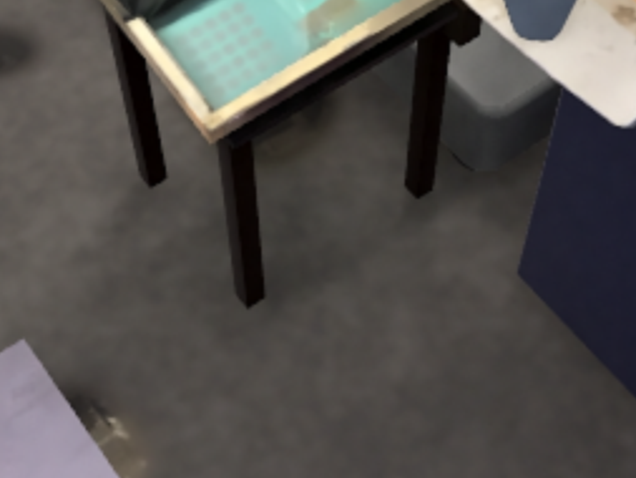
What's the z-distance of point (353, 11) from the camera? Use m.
~2.14 metres
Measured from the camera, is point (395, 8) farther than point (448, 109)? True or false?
false
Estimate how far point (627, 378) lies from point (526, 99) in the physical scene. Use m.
~0.58 metres
